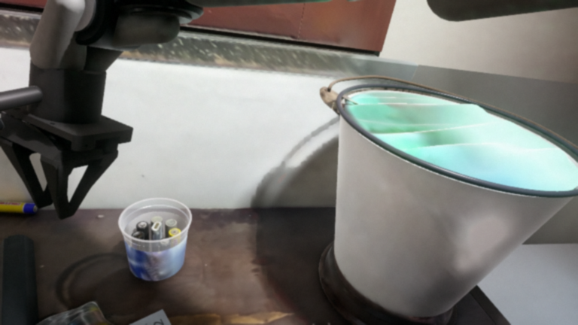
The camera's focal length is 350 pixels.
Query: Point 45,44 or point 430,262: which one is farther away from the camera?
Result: Point 430,262.
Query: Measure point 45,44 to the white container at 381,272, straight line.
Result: 36.6 cm.
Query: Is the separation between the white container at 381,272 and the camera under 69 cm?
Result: Yep.
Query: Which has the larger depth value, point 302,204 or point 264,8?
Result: Point 302,204.
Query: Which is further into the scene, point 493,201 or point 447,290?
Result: Point 447,290.
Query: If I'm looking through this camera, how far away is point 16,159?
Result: 30.8 cm.
